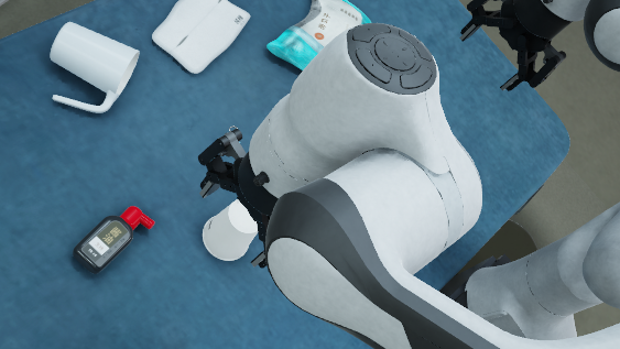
**Question:** distance camera the black bottle located at (106, 235)
[cm] Answer in a sentence.
**Answer:** I'd estimate 99.5 cm.

**Question:** What's the distance to pixel (35, 238) from the camera position? [cm] Tell me briefly.
**Answer:** Maybe 98.3 cm.

**Question:** What distance separates pixel (223, 327) from the camera? [cm] Tell me briefly.
**Answer:** 104.1 cm or so.

**Question:** Measure the straight-line distance from the white cup located at (90, 63) to the black bottle located at (106, 235). [cm] Tell me briefly.
**Answer:** 25.6 cm or so.

**Question:** Range to the white cup located at (90, 63)? [cm] Tell me briefly.
**Answer:** About 106.5 cm from the camera.

**Question:** So how far away from us is pixel (176, 322) in this picture? [cm] Answer in a sentence.
**Answer:** I'd estimate 101.6 cm.

**Question:** I'm trying to figure out how much farther back pixel (512, 313) is than pixel (378, 221). Any idea? [cm] Tell me briefly.
**Answer:** Approximately 66.8 cm.

